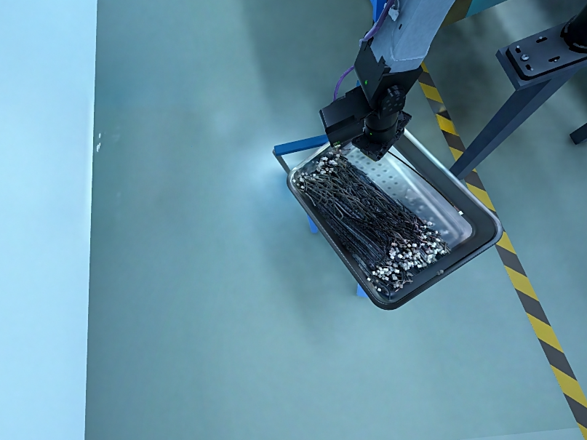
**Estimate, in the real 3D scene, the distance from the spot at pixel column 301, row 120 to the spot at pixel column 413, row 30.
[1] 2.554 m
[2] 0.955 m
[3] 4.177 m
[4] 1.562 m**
[2]

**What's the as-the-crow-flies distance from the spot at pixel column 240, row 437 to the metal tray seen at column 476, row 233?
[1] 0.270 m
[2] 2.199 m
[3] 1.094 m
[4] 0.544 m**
[3]

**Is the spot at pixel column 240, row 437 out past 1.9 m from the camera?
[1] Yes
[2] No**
[2]

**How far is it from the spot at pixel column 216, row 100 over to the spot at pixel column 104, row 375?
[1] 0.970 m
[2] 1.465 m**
[2]

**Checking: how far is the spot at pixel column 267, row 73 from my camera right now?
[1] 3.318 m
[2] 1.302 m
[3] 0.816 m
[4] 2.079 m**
[2]

